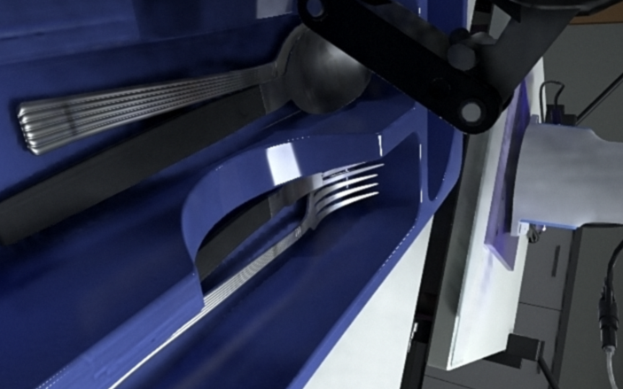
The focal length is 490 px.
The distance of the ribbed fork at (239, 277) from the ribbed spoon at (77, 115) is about 4 inches.
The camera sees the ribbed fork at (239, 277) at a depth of 8 inches.
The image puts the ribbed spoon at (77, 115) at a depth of 5 inches.
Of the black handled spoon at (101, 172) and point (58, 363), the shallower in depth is point (58, 363).
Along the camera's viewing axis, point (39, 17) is 3 inches out.
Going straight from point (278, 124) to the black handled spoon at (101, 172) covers 4 inches.
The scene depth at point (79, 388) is 4 inches.
